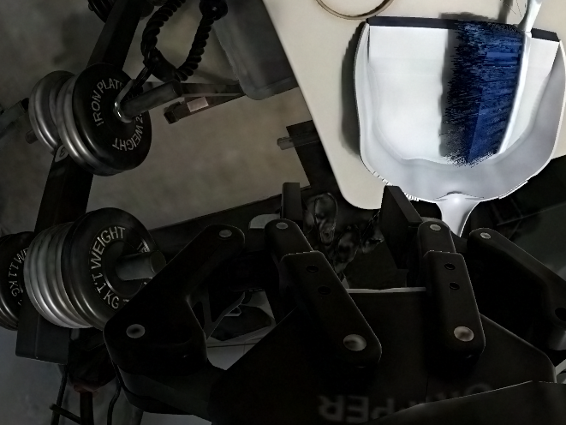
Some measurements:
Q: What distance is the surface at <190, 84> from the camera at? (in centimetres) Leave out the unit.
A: 86.3
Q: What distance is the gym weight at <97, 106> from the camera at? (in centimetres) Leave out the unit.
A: 44.0
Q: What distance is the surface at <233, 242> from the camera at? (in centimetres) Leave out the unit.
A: 11.3
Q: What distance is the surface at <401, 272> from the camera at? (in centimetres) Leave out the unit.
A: 195.3
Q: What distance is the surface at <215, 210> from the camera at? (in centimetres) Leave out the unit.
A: 172.5
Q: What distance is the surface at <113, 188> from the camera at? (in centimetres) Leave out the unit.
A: 167.8
